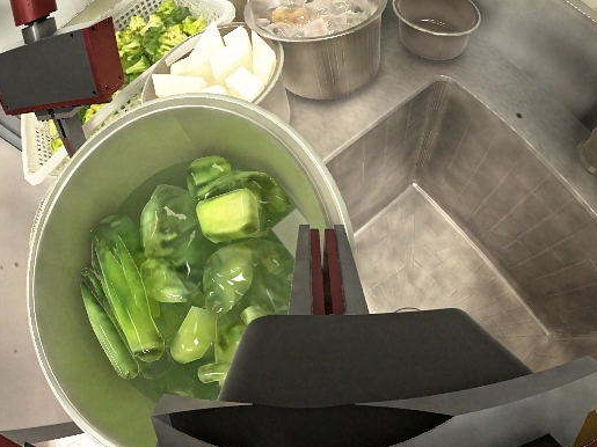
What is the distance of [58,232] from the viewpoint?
0.479 ft

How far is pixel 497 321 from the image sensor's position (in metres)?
0.591

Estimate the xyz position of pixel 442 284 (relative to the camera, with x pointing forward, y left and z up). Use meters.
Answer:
(0.644, -0.304, -0.132)

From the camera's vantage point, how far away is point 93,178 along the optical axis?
0.504 feet

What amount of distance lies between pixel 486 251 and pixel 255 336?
734 mm

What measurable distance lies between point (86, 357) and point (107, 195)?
92 millimetres

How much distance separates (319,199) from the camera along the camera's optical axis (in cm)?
11.3

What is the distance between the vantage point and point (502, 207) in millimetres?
487

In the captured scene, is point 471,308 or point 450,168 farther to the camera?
point 471,308

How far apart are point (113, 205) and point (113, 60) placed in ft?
0.570

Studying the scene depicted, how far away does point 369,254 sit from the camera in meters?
0.694

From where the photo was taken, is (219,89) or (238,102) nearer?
(238,102)

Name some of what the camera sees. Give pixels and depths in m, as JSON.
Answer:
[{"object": "white plastic basket", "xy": [213, 4], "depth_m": 0.395}]

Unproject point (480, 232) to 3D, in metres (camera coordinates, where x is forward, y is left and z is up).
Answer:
(0.606, -0.376, -0.022)

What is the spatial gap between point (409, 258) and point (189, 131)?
2.008 ft

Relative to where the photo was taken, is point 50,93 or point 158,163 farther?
point 50,93

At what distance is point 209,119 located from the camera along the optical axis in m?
0.141

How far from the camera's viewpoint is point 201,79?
31.3 centimetres
